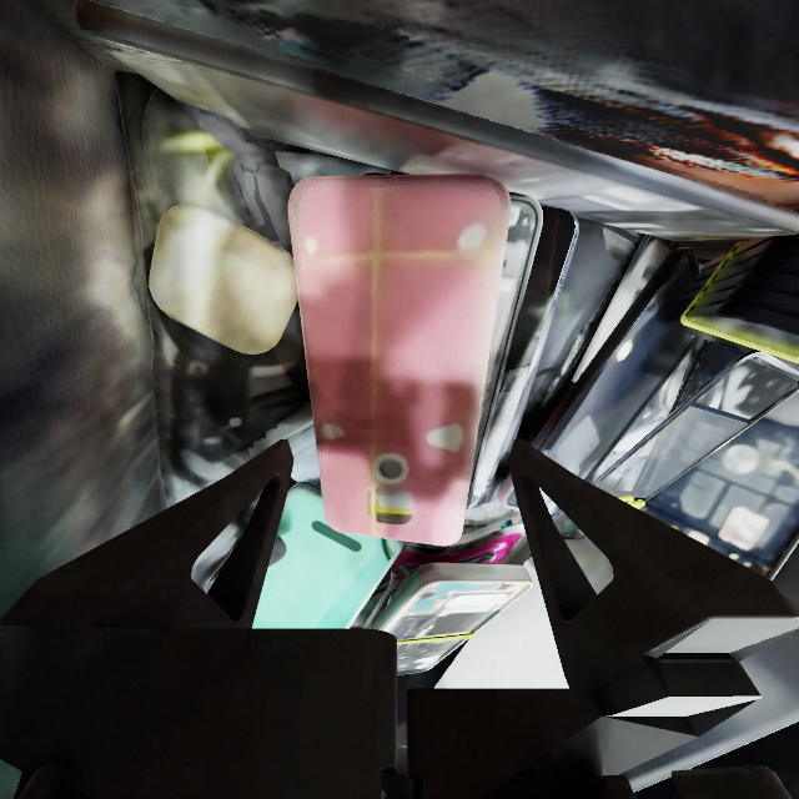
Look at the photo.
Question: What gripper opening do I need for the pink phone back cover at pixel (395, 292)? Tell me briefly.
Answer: It's about 7.7 centimeters across.

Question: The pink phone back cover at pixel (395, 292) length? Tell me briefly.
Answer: I'd put the pink phone back cover at pixel (395, 292) at 16.5 centimeters.

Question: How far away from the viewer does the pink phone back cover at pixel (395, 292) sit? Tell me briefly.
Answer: Roughly 10.7 centimeters from the viewpoint.

